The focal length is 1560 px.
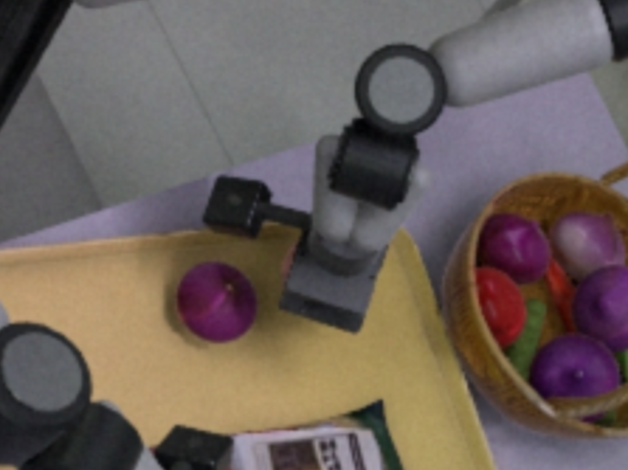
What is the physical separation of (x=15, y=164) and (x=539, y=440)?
804 millimetres

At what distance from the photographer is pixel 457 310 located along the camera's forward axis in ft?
4.471

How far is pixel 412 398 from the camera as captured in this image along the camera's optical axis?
4.473ft

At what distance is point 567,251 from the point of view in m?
1.435

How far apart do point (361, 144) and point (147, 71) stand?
4.099ft

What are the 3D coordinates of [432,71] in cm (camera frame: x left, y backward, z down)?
(-8.1, -107.5, -11.2)

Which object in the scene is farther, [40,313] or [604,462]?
[604,462]

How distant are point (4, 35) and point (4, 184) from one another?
1.345ft

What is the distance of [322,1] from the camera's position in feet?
8.262

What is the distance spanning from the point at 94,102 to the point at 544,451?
3.490 ft

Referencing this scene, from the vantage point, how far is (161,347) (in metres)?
1.279

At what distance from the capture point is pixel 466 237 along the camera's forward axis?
1.385m

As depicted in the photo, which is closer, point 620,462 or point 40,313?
point 40,313

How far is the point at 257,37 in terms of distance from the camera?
2429 millimetres

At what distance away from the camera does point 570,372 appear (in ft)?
4.459

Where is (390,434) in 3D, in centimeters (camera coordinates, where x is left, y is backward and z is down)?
(-6.5, -132.2, 17.1)
